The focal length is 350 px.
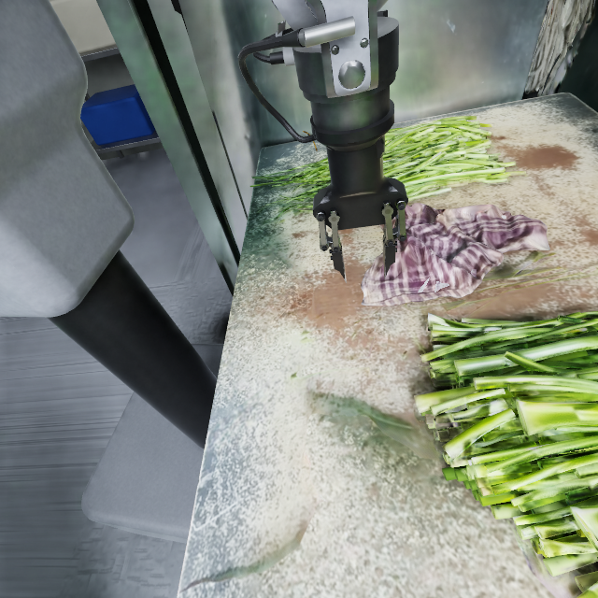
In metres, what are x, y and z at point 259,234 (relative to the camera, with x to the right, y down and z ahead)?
(-0.067, -0.109, 0.586)

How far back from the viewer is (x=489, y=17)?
0.63m

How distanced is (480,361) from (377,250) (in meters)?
0.23

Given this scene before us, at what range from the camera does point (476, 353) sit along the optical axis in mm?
337

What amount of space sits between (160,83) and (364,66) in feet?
2.17

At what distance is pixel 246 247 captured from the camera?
569 millimetres

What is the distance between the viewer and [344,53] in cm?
20.7

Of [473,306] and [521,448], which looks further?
[473,306]

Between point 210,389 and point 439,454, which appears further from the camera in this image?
point 210,389

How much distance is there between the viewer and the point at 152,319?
0.54 metres

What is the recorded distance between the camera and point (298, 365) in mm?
403

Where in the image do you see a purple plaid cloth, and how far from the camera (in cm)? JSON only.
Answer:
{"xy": [457, 241], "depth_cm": 47.1}

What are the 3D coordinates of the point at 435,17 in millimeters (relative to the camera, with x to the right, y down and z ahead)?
(248, -510, 633)

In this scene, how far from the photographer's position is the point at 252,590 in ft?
0.91

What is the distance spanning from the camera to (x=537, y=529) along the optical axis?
0.25m

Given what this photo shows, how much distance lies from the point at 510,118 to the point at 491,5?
0.19 m

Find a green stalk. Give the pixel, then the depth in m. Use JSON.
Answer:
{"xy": [490, 383], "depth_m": 0.287}

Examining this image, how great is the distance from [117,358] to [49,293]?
183 millimetres
